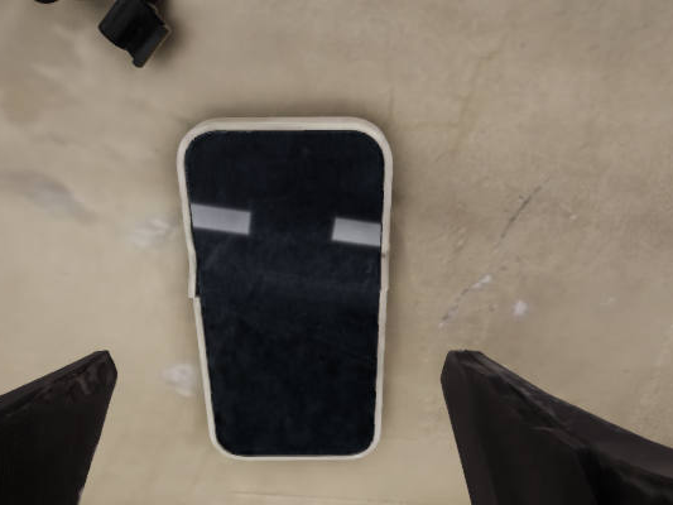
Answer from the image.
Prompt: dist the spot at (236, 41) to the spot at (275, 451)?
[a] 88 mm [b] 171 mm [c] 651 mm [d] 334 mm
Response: b

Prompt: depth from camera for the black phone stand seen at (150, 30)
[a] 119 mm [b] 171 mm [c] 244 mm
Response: b

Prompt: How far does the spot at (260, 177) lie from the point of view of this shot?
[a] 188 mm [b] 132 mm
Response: a

